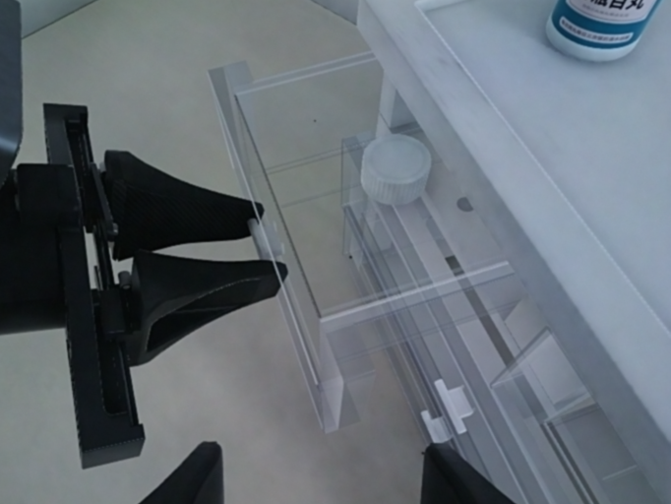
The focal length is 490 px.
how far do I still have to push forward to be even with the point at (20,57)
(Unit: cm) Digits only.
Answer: 4.1
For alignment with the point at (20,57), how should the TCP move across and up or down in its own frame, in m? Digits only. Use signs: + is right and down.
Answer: -0.086, -0.104
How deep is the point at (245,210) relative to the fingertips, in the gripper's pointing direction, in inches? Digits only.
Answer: 4.9
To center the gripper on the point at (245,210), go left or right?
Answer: left
